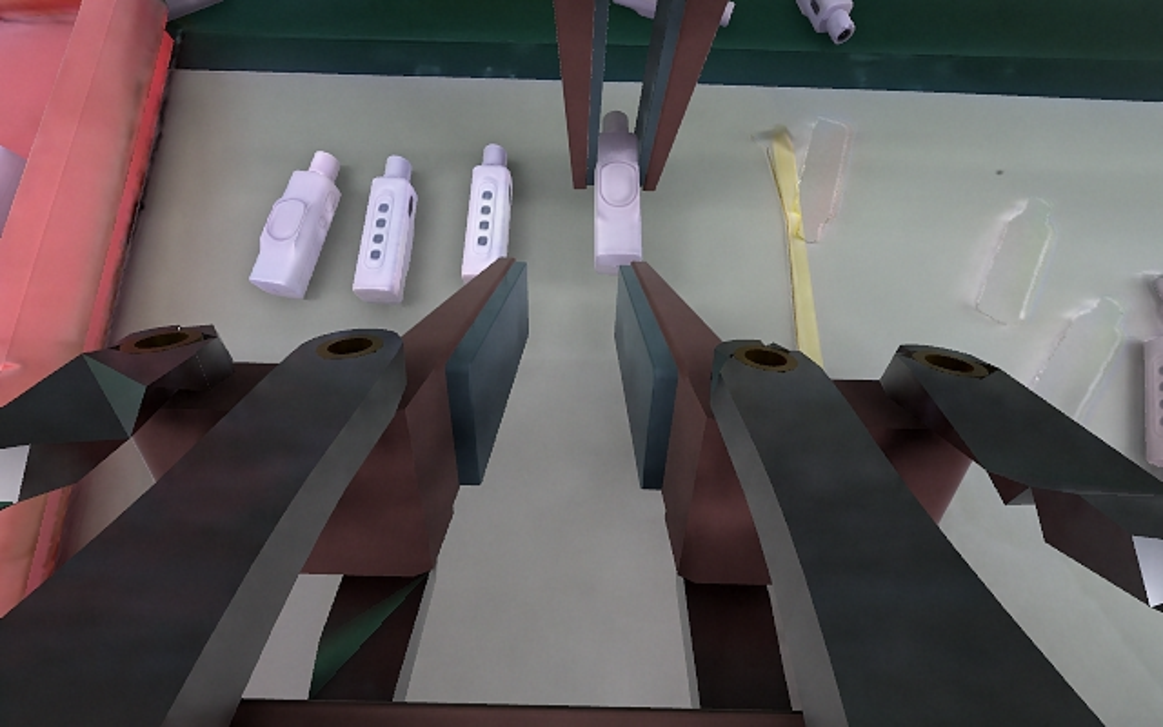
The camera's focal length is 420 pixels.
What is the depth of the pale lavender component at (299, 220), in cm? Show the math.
Real size ≈ 5.7 cm
Edges: (272, 294), (324, 152)
Size in the image = √((324 - 272)² + (294 - 152)²) = 151 px
Depth = focal length × real size / size in the image = 420 × 5.7 / 151 = 15.9 cm
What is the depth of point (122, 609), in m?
0.017
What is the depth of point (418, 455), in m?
0.044
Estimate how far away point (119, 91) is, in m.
0.153
